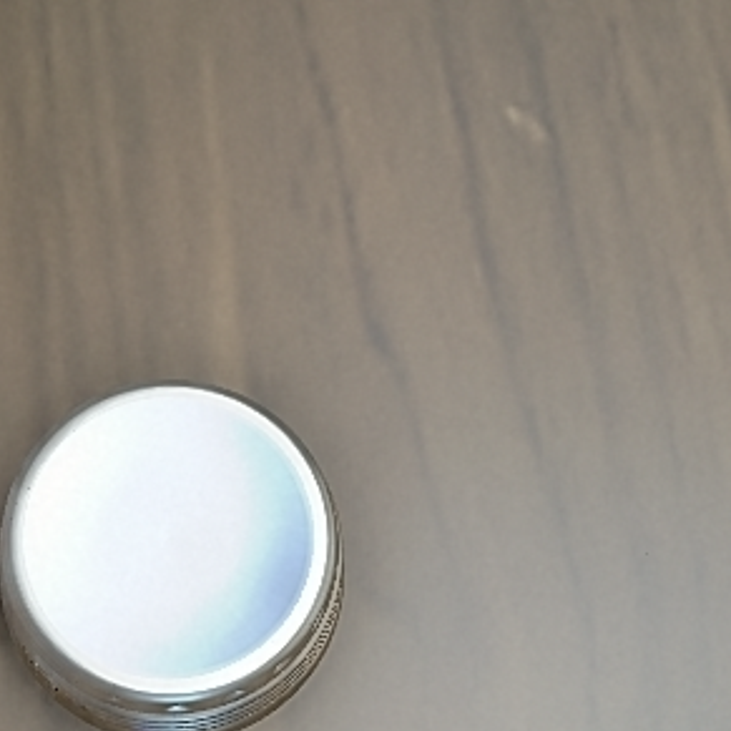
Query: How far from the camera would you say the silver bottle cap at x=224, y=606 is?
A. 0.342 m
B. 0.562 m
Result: A
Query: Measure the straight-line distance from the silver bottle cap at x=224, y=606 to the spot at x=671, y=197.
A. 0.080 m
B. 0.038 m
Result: A
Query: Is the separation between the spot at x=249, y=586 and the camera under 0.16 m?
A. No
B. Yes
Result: A
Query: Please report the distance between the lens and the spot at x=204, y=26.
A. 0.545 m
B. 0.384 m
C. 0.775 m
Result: B
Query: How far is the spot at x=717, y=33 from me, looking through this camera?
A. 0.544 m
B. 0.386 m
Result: B
